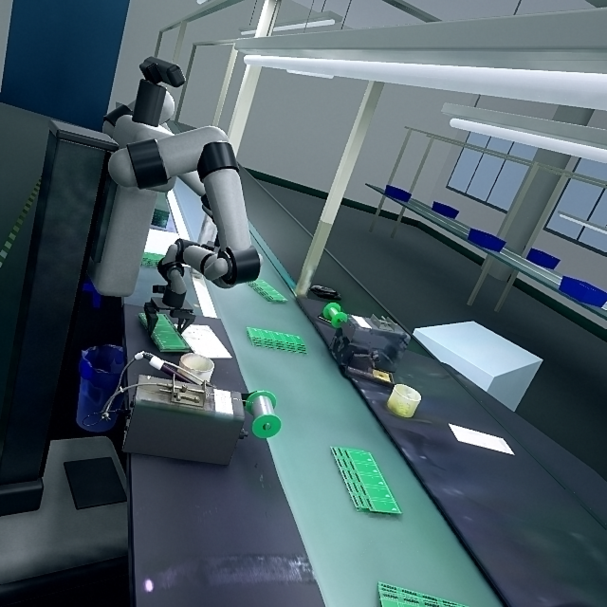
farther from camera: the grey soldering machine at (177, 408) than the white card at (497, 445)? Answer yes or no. No
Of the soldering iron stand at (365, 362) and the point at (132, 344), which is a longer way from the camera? The soldering iron stand at (365, 362) sits farther back.
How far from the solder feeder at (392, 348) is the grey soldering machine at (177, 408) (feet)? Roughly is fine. That's roughly 3 ft.
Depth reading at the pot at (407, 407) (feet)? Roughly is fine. I'd say 5 ft.
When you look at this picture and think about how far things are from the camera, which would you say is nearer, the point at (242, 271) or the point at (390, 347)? Looks like the point at (242, 271).
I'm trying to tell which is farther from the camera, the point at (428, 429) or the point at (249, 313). The point at (249, 313) is the farther one.
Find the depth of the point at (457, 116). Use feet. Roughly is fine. Roughly 5 ft from the viewpoint.
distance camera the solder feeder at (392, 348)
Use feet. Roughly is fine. Close to 6 ft.
